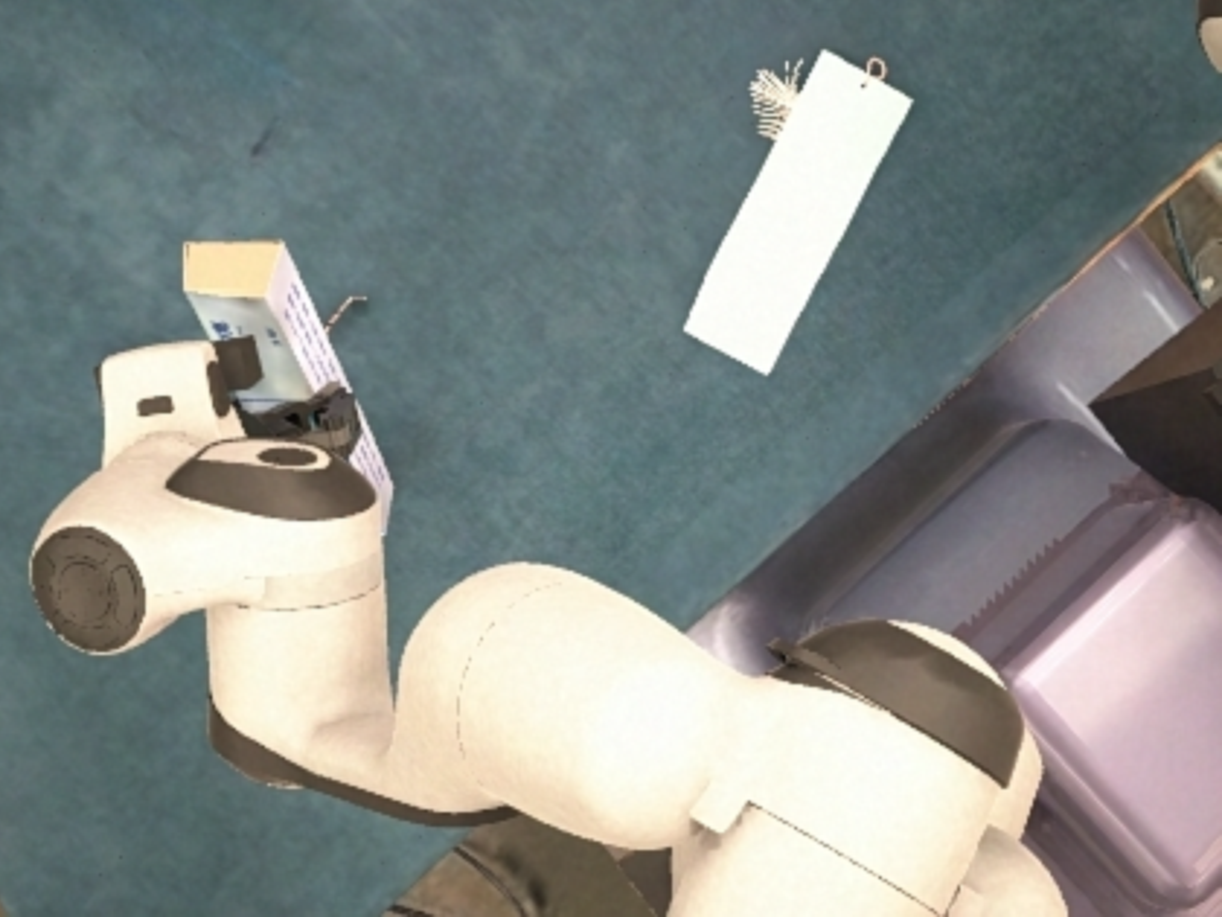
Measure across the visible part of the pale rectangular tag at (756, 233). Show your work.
True size ≈ 20.8 cm
Edges: (701, 340), (846, 64)
Size in the image = √((846 - 701)² + (340 - 64)²) = 312 px
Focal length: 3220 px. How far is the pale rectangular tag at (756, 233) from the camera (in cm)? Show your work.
Distance from the camera = focal length · true size / size in the image = 3220 · 20.8 / 312 = 214.7 cm
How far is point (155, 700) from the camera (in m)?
2.09
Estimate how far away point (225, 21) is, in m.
2.13
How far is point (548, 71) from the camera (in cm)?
213.9
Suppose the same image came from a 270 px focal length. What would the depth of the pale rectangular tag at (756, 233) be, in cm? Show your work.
Distance from the camera = focal length · true size / size in the image = 270 · 20.8 / 312 = 18.0 cm
